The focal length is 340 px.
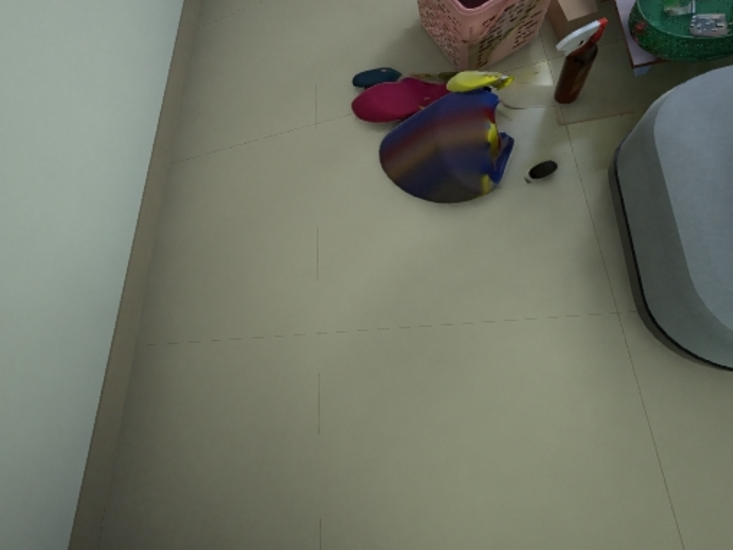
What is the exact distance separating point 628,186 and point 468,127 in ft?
1.339

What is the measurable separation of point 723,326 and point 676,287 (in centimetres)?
8.7

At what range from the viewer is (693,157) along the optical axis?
2.139ft

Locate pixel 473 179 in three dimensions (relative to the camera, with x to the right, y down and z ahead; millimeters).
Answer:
(322, -286, 972)

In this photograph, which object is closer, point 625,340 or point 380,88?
point 625,340

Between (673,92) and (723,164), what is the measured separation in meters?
0.190

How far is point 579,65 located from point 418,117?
42.4 cm

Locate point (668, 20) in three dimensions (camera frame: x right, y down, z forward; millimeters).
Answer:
(724, -606, 790)

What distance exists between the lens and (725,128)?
64.3 centimetres

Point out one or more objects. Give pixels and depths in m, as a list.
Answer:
- pink plastic basket (471,39): 0.971 m
- striped bag (464,167): 0.967 m

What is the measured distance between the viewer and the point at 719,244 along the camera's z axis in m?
0.614

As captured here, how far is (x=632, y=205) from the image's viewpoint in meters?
0.779

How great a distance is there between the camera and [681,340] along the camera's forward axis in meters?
0.716

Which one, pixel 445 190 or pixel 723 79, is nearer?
pixel 723 79

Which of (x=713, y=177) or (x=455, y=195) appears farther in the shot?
(x=455, y=195)

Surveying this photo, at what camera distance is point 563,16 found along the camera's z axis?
38.72 inches

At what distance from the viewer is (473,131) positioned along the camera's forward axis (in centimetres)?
94.3

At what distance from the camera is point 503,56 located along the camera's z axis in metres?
1.090
